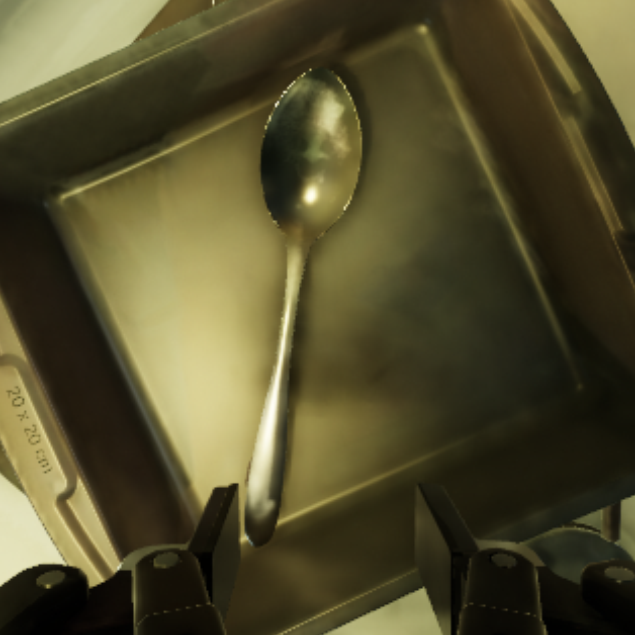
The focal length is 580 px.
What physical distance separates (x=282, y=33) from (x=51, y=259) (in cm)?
12.6

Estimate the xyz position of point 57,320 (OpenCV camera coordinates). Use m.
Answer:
(-0.099, 0.001, 0.219)

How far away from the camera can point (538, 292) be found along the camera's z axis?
0.247 metres

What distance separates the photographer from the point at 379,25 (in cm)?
22.8

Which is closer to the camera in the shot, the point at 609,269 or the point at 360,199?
the point at 609,269

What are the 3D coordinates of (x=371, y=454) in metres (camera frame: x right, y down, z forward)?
(0.023, 0.058, 0.253)

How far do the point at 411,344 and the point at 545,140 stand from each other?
96 millimetres

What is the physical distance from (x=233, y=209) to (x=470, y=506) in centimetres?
15.1

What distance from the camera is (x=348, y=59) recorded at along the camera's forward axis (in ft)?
0.779

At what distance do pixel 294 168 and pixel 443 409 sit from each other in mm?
120

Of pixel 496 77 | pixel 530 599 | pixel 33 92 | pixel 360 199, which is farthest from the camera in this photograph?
pixel 360 199

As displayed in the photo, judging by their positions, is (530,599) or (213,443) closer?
(530,599)

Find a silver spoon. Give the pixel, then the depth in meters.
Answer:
[292,183], 0.236 meters

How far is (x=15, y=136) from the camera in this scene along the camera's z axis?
0.198 m

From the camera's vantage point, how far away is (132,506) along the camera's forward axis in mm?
220

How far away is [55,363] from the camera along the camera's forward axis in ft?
0.692

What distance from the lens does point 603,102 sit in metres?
0.196

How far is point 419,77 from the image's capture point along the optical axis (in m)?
0.240
